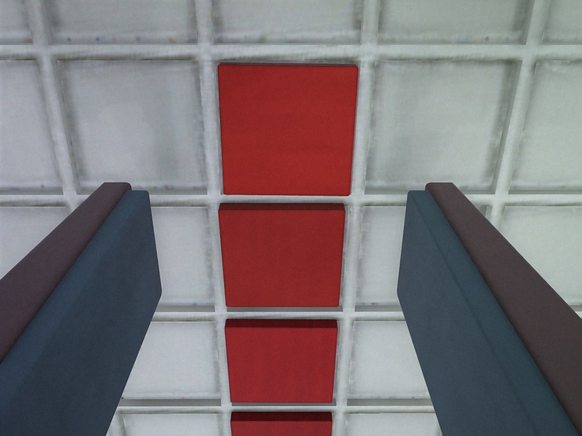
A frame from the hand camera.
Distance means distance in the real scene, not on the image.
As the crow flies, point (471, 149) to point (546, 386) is 0.069 m.
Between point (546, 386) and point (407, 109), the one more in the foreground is point (546, 386).
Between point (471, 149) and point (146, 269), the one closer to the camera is point (146, 269).
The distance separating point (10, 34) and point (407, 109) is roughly 0.075 m.
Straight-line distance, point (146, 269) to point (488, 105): 0.071 m.
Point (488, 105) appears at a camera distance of 0.099 m.
